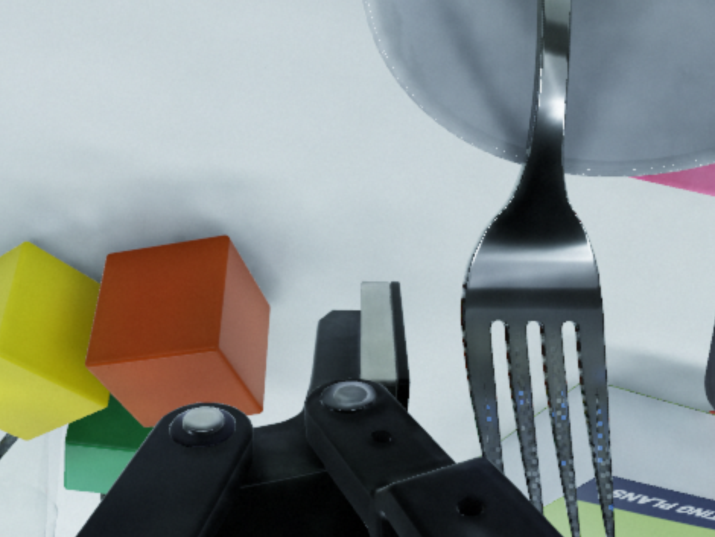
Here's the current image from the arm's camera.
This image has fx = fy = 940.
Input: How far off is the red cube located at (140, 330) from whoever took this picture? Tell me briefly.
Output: I'd estimate 0.326 metres.
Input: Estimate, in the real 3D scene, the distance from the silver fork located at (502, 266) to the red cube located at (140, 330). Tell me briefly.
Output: Best guess: 0.193 metres.
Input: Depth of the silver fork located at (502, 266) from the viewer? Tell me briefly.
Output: The depth is 0.163 metres.
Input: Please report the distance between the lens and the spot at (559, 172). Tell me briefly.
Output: 0.160 metres.
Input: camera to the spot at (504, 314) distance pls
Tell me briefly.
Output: I'd estimate 0.162 metres.
